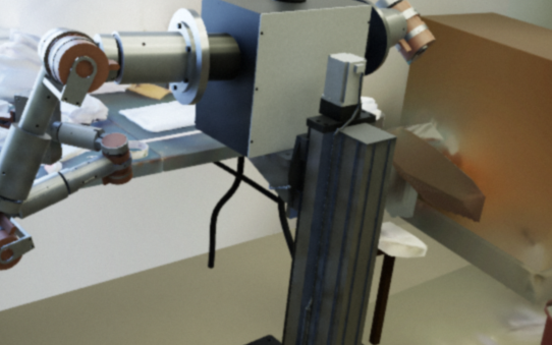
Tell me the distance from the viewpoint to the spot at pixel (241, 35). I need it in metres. 1.37
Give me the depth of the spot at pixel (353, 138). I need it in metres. 1.35
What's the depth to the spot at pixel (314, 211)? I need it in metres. 1.43
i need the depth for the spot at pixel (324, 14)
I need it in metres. 1.42
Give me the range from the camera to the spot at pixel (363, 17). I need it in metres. 1.49
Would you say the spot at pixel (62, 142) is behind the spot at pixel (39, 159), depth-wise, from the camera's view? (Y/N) Y.
